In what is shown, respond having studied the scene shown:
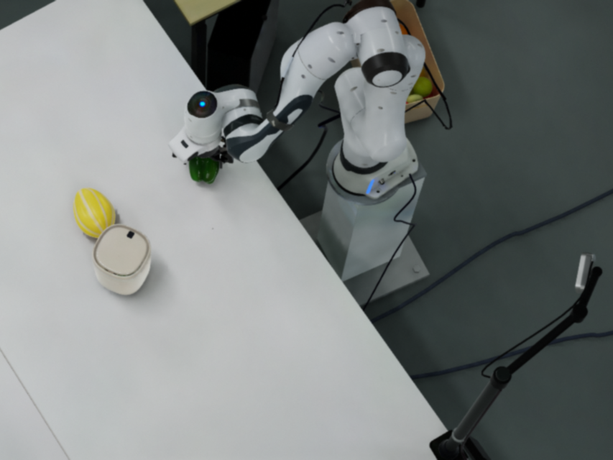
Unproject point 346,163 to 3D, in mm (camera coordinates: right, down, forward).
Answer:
(101, -170, 4352)

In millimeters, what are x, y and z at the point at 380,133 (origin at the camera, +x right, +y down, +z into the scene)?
(178, -233, 4088)

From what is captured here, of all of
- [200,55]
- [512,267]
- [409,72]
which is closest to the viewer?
[409,72]

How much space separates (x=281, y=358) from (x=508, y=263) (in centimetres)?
118.6

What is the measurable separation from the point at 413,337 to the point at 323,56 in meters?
1.394

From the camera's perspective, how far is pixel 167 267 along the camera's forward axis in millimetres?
4216

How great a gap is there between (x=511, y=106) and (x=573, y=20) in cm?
37.7

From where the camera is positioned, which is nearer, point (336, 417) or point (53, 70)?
point (336, 417)

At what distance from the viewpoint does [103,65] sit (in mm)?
4416

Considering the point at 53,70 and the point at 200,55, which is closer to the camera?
the point at 53,70

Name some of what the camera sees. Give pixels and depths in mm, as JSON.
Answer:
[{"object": "white garbage bin", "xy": [136, 250], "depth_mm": 4078}, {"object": "yellow striped melon", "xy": [101, 210], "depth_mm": 4168}]

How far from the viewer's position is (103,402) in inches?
160.44

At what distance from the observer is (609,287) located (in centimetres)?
509.5

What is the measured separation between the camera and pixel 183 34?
17.474 feet

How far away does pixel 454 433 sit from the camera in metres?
3.922

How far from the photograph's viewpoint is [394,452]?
4075mm

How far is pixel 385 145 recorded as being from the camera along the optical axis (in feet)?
13.435

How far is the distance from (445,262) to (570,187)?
18.45 inches
